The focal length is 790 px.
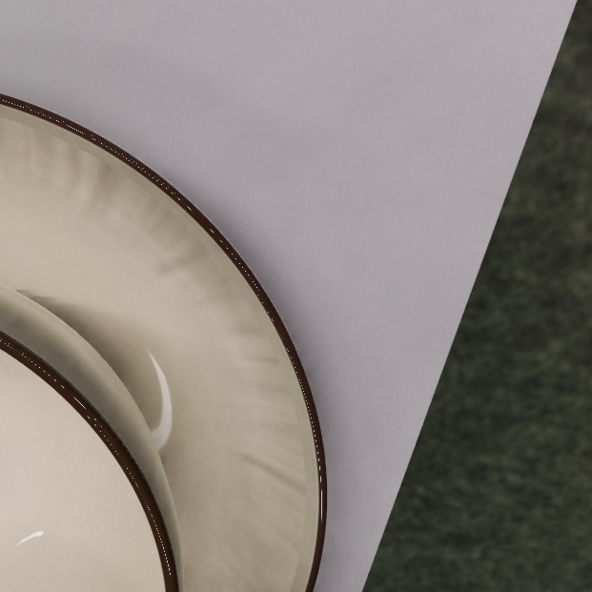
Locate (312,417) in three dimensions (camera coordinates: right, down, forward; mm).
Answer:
(3, 25, 163)

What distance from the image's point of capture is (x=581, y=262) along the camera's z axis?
0.821 metres

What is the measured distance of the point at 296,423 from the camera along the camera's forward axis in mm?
168

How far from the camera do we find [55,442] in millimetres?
172

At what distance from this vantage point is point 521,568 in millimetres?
907

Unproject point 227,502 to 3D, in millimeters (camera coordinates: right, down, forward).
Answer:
(-17, 51, 191)

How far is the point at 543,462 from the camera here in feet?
2.869

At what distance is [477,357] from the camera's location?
2.760 ft

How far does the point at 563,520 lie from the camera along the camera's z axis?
0.893 metres

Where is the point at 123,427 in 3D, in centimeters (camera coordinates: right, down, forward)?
(-2.8, 2.1, 12.3)

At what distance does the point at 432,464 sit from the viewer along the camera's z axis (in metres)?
0.870

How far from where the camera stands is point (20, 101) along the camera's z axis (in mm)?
146

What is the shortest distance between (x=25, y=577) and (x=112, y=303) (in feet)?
0.226
